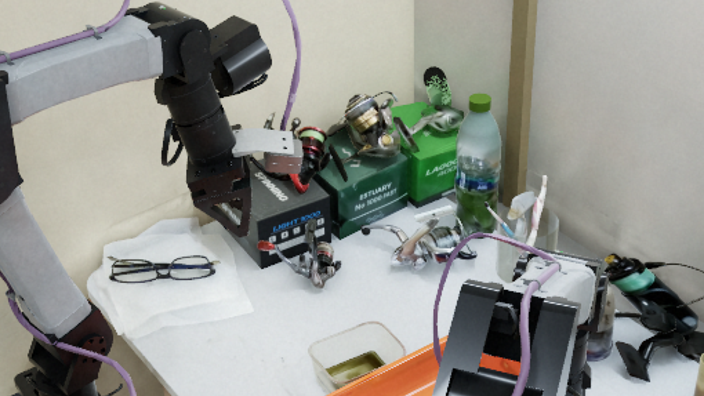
1. How much distance separates the camera from the fishing reel at (439, 250)?
[a] 1.2 ft
[b] 2.5 ft
[c] 0.6 ft
[d] 5.0 ft
d
2. Estimate the distance between the camera and the white tissue sheets at (184, 236).
[a] 3.0 ft
[b] 5.4 ft
b
3. Need depth of the point at (87, 171) from the camera.
[a] 5.0 ft
[b] 2.3 ft
[c] 3.4 ft
a
4. Distance of the point at (129, 166) relative to the point at (131, 226)?
[a] 0.6 ft
[b] 1.2 ft
[c] 0.2 ft
[d] 0.3 ft
d
5. Please estimate how far the point at (209, 39) lies from the fishing reel at (439, 250).
[a] 1.1 ft
[b] 1.7 ft
b
6. Estimate the camera's range to the point at (129, 166).
[a] 7.3 ft
[b] 5.1 ft
b
7. Am I right that the point at (272, 214) is closer to the camera than the point at (209, 39), or not?
[a] No
[b] Yes
a
